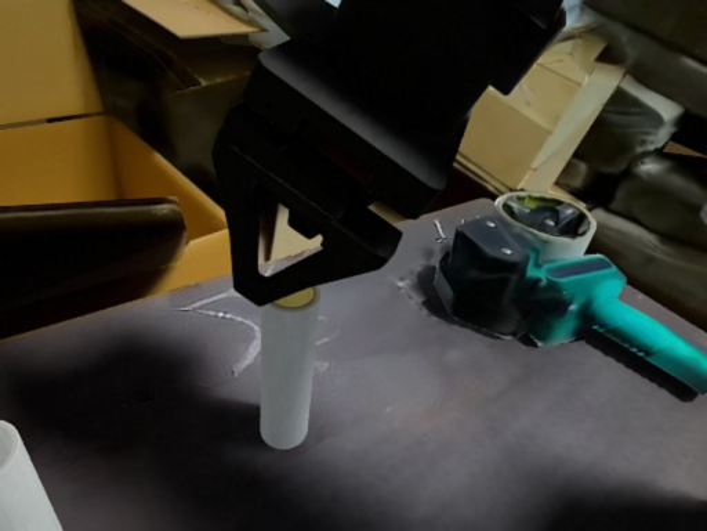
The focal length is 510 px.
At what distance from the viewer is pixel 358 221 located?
0.167 metres

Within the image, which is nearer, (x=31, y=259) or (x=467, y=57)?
(x=467, y=57)

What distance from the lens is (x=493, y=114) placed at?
1168mm

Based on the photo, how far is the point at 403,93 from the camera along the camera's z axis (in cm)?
15.5

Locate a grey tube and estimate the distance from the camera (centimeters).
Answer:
(287, 418), 28.6 centimeters

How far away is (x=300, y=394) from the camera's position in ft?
0.911

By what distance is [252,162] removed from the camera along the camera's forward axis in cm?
15.6

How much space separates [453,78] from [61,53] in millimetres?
990

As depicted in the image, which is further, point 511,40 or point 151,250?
point 151,250

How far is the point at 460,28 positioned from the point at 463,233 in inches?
10.34

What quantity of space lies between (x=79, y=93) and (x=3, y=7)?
17.5 cm

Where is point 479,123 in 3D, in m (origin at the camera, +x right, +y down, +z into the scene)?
(0.289, -0.324, 1.159)

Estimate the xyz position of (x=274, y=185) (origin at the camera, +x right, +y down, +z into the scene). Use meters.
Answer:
(-0.025, -0.025, 0.158)

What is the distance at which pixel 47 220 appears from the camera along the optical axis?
0.465 m

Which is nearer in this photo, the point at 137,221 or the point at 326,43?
the point at 326,43

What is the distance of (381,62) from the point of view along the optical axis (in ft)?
0.498

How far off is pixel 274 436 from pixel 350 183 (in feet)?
0.614

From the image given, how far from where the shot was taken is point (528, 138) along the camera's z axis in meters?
1.139
